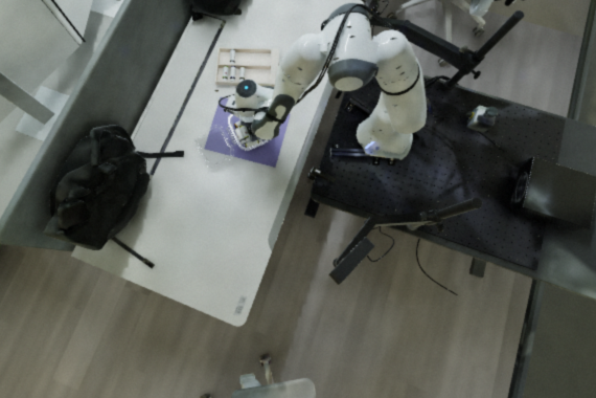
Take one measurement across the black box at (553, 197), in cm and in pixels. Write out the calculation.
Real span ≈ 22.2 cm
Edges: (546, 222), (563, 166)
Span in the image = √((563 − 546)² + (222 − 166)²) = 59 px
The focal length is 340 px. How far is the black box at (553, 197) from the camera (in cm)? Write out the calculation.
Depth = focal length × real span ÷ span in the image = 340 × 22.2 ÷ 59 = 127.9 cm
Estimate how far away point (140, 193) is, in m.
1.40
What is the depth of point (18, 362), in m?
1.98
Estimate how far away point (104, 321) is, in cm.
202.4
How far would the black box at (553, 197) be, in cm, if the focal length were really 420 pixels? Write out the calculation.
Depth = focal length × real span ÷ span in the image = 420 × 22.2 ÷ 59 = 158.0 cm
